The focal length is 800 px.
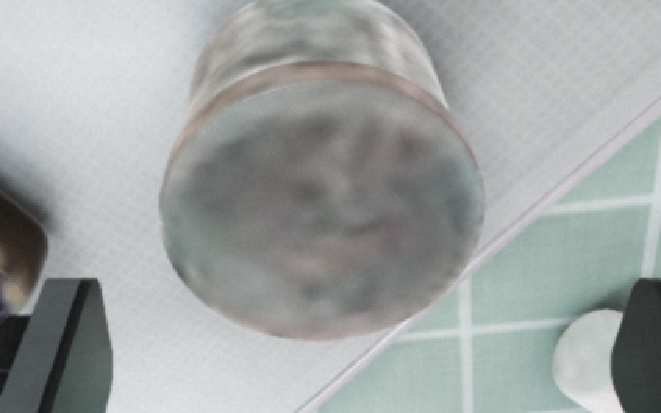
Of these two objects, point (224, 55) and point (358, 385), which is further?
point (358, 385)

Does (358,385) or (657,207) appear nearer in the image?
(657,207)

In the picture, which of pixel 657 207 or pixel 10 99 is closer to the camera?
pixel 10 99

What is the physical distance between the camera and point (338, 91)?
0.409 ft

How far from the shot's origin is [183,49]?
16.9cm

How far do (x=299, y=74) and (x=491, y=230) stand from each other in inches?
3.69

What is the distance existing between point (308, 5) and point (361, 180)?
0.128 ft

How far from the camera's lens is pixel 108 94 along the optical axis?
174 millimetres

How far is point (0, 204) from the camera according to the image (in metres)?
0.18

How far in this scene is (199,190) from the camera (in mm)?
134

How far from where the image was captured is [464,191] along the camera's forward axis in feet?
0.45

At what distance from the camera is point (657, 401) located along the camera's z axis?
0.11 metres

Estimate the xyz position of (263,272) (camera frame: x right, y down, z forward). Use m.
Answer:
(-0.012, 0.012, 0.145)

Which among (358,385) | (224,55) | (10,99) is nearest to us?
(224,55)

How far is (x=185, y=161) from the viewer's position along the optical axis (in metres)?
0.13

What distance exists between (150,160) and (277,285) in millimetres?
55

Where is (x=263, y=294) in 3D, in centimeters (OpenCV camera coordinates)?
(-1.3, 1.6, 14.8)

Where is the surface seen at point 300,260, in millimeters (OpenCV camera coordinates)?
(-5, 10, 144)

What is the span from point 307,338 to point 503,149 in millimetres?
68

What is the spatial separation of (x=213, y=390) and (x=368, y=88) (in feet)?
0.44

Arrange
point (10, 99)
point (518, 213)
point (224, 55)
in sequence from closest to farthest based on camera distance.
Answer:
point (224, 55)
point (10, 99)
point (518, 213)

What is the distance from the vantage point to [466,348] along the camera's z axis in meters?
0.23

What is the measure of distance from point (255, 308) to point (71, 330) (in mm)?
52
